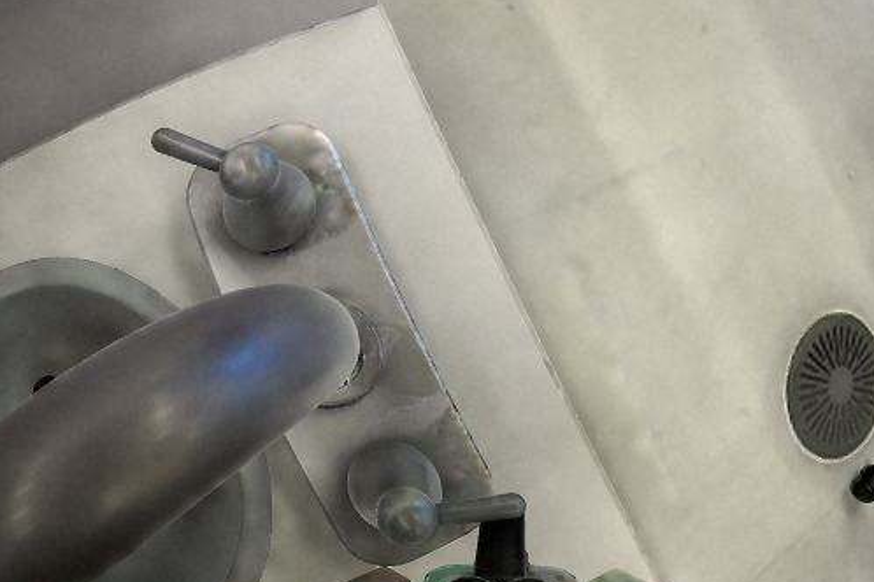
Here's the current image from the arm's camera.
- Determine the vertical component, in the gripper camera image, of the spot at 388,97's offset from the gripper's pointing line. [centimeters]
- Up 13.9 centimeters.
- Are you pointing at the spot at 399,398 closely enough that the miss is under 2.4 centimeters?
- No.
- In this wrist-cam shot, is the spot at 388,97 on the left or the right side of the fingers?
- Left.
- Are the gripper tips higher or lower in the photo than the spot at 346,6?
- Lower.
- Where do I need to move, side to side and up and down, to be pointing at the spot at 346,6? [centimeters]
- Left 6.6 centimeters; up 17.7 centimeters.
